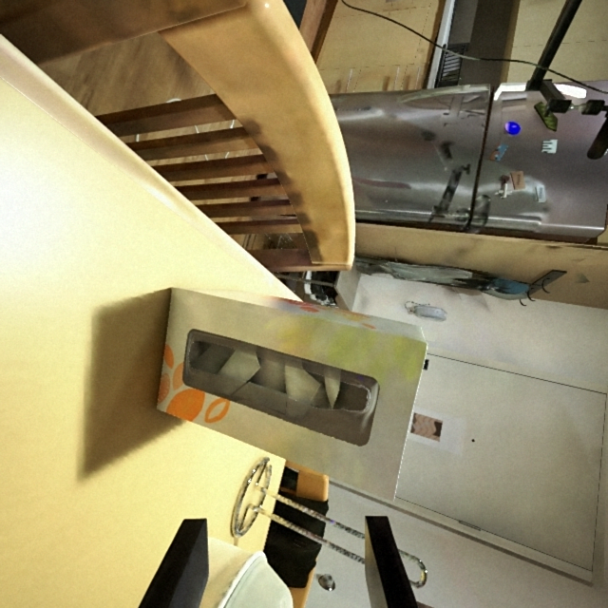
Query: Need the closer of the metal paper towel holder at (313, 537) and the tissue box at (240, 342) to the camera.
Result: the tissue box
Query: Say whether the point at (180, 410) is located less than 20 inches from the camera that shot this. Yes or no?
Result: yes
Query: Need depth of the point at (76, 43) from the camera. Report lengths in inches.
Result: 7.7 inches
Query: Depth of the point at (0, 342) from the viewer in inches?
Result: 6.5 inches
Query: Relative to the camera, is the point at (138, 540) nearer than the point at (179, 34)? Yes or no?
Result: no
